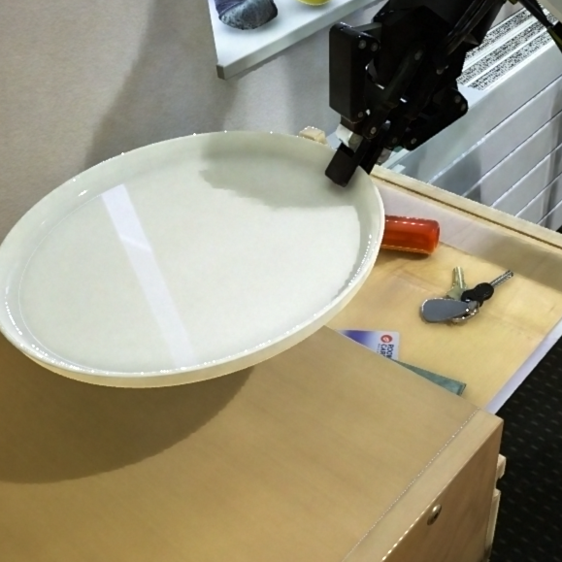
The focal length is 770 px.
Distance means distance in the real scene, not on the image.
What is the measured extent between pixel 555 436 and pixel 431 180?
1.903 ft

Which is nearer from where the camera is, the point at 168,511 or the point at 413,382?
the point at 168,511

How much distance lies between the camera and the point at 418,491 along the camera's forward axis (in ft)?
1.511

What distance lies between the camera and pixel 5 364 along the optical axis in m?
0.587

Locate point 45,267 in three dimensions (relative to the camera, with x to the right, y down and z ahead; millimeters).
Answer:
(-162, -9, 539)

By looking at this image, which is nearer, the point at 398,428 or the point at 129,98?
the point at 398,428

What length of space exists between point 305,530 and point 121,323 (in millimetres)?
167

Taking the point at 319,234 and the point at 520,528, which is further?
the point at 520,528

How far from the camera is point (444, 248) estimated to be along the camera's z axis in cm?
70.1

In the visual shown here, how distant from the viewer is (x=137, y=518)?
1.541 feet

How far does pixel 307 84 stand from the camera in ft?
3.256

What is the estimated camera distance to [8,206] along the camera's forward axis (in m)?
0.738

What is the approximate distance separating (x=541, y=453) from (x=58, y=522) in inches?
41.74

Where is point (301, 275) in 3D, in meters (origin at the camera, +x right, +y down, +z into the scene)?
(0.013, -0.004, 0.488)

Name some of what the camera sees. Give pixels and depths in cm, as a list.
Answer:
- orange screwdriver (419, 239): 68.1 cm
- keys (466, 305): 62.9 cm
- plate (189, 213): 56.3 cm

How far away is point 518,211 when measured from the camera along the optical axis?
1360mm

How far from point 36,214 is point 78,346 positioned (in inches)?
5.77

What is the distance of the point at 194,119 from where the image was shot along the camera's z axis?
0.872 meters
